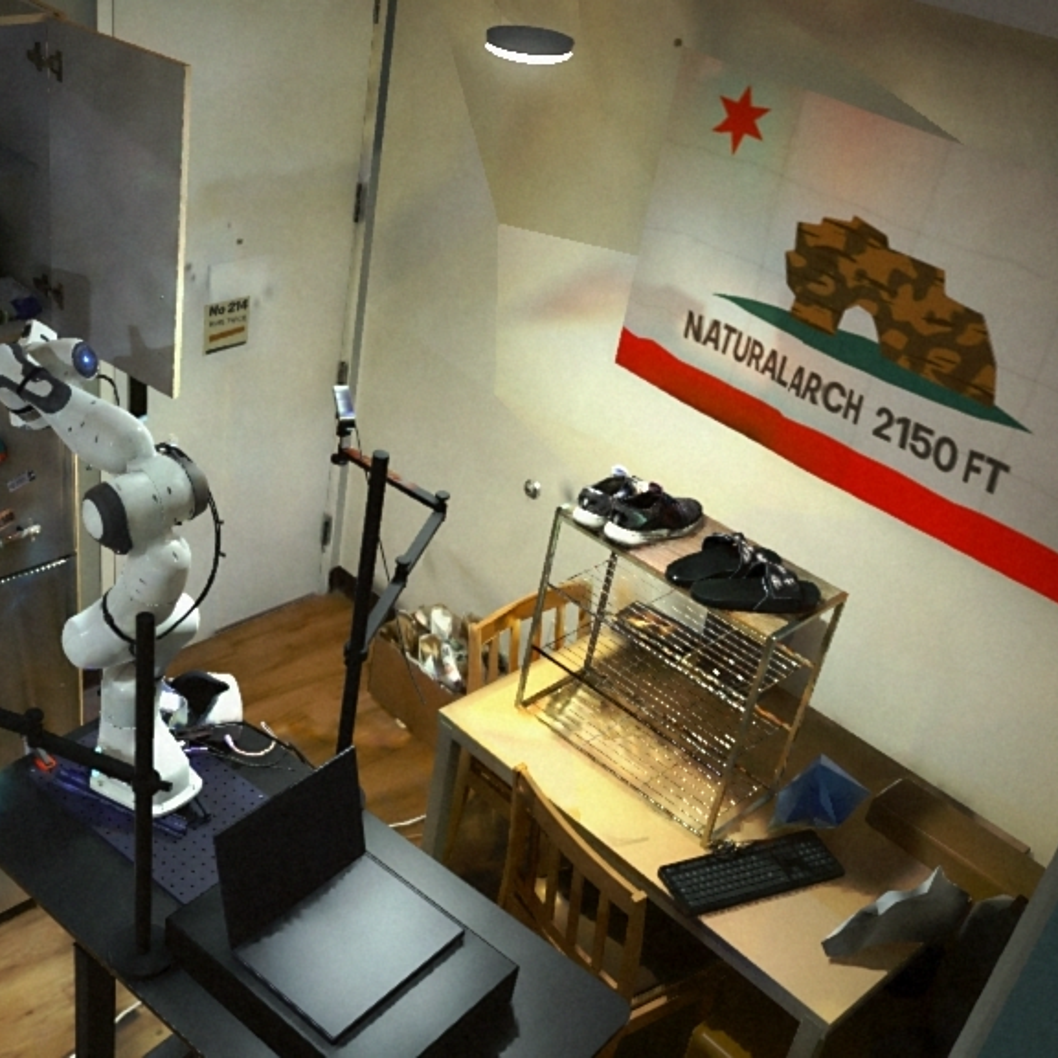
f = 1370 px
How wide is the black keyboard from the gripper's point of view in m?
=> 0.15 metres
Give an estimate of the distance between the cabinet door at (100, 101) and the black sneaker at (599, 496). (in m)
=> 1.40 metres
